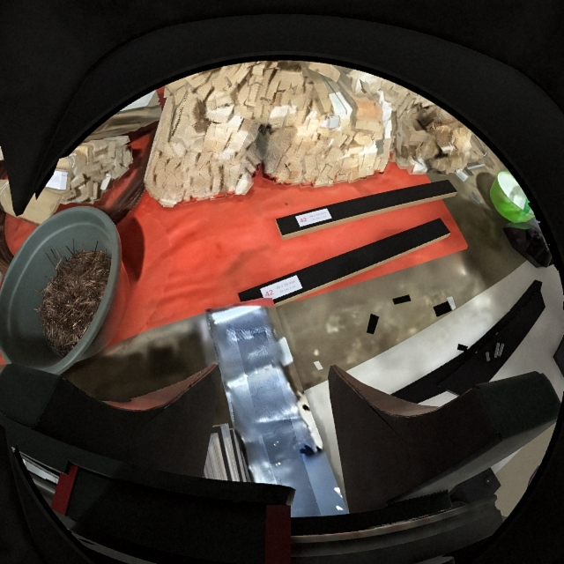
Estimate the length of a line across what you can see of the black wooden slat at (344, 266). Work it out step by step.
True span ≈ 4.1 cm
Opposite edges: (340, 254), (349, 277)
Apparent span = √((349 - 340)² + (277 - 254)²) = 25 px
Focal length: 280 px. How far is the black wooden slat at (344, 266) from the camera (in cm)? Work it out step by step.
Depth = focal length × true span / apparent span = 280 × 4.1 / 25 = 45.9 cm
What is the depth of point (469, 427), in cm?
3.4
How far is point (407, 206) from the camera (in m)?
0.524
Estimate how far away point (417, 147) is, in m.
0.527
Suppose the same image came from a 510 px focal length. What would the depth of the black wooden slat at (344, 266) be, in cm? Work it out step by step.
Depth = focal length × true span / apparent span = 510 × 4.1 / 25 = 83.6 cm
